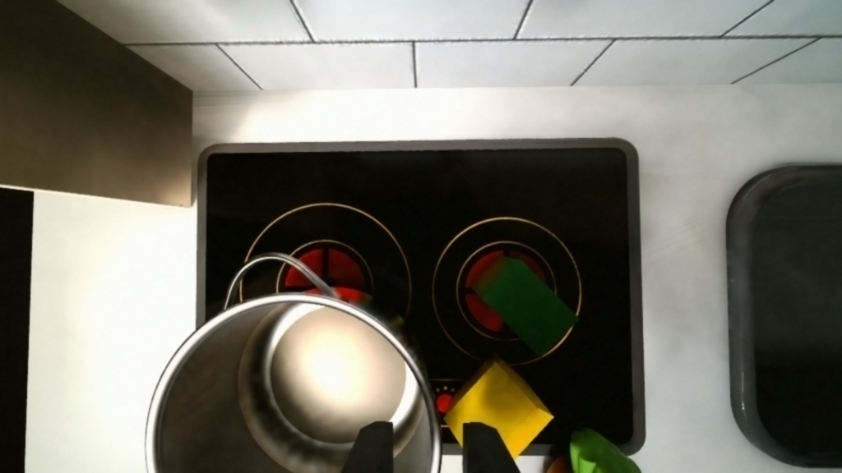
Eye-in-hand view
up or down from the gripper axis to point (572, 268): up
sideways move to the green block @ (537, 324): right 5.1 centimetres
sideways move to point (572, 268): right 9.0 centimetres
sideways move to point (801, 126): right 23.3 centimetres
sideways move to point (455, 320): right 1.8 centimetres
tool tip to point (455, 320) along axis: 5.5 centimetres
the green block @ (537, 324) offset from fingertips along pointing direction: 2.0 centimetres
